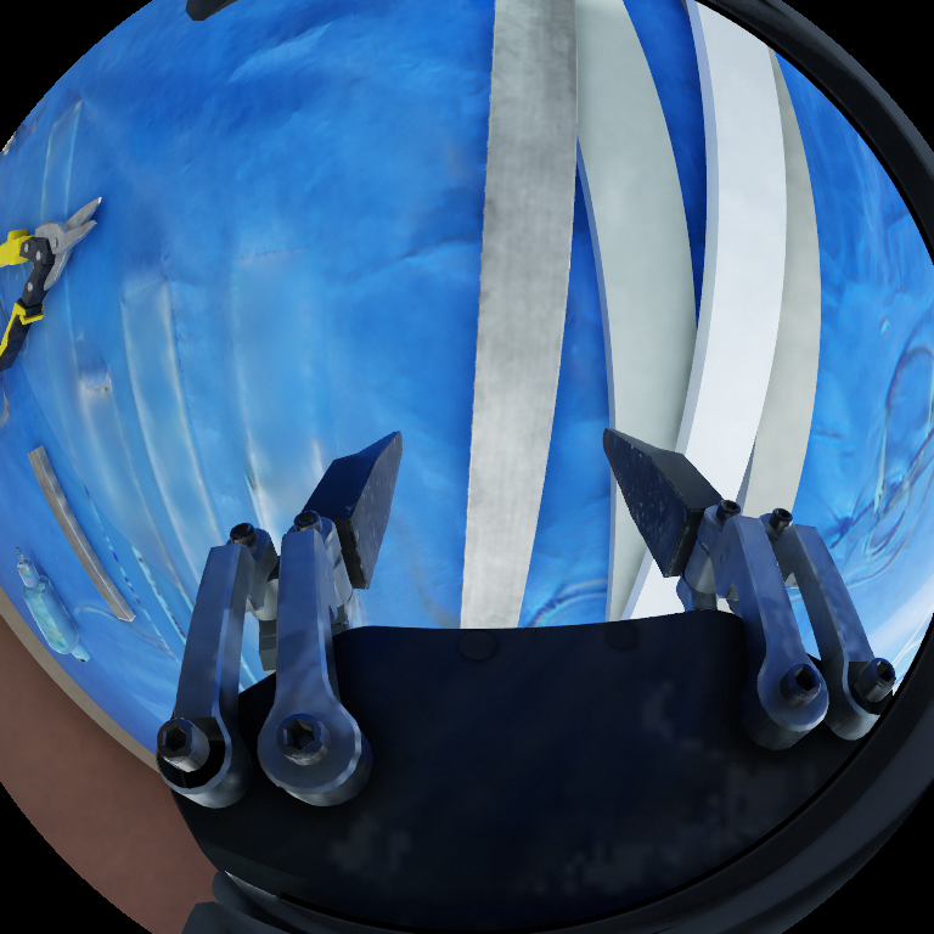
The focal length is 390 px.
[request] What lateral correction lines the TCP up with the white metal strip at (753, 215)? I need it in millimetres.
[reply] 121 millimetres right.
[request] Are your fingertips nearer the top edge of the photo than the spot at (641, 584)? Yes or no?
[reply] Yes.
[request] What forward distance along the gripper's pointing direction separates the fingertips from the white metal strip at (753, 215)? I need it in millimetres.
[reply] 40 millimetres.
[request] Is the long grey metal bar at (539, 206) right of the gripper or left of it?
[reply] Right.
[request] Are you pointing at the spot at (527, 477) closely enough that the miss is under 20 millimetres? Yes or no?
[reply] No.
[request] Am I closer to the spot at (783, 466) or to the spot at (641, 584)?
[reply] The spot at (641, 584).
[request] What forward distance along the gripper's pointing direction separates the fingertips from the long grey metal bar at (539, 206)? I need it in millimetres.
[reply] 48 millimetres.
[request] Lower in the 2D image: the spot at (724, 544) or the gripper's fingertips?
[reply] The spot at (724, 544).
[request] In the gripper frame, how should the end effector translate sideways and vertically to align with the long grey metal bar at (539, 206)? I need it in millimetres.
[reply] 17 millimetres right, 84 millimetres up.
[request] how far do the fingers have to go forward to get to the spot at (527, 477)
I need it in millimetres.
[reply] 42 millimetres.
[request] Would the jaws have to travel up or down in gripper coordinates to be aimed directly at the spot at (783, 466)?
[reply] Down.
